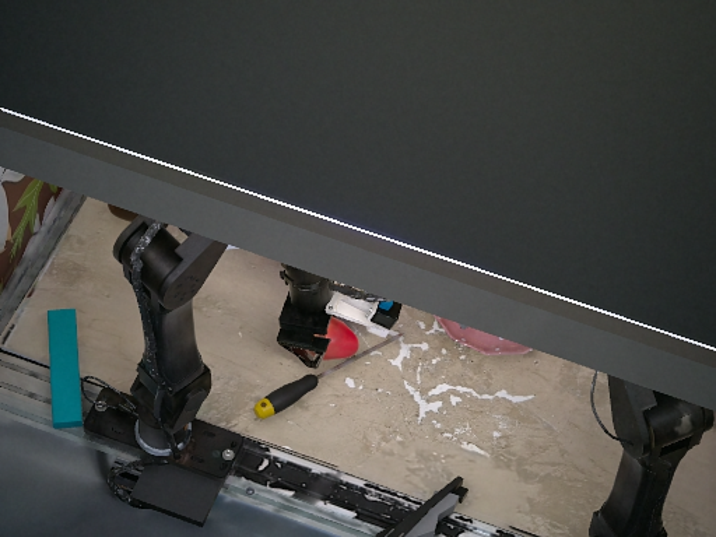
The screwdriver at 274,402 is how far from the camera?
2.48 meters
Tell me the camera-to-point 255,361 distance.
2.55 meters
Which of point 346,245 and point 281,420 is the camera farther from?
point 281,420
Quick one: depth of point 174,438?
2.39 meters
